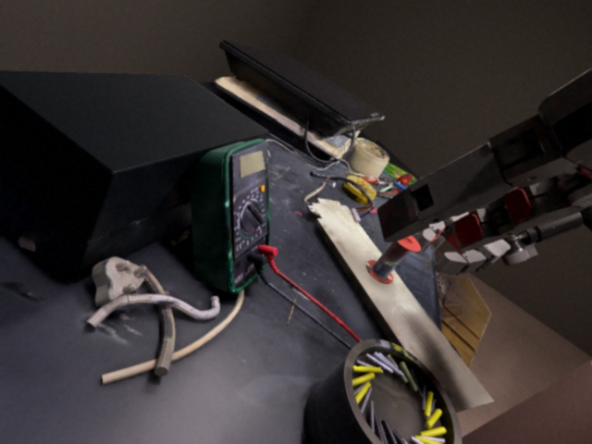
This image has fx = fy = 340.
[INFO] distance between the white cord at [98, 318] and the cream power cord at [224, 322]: 0.106 m
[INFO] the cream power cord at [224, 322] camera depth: 0.324 m
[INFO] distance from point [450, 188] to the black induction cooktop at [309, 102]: 0.480 m
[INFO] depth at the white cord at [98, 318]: 0.270 m
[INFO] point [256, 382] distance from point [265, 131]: 0.271 m
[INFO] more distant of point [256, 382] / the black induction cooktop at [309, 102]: the black induction cooktop at [309, 102]
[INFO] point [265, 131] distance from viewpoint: 0.405 m
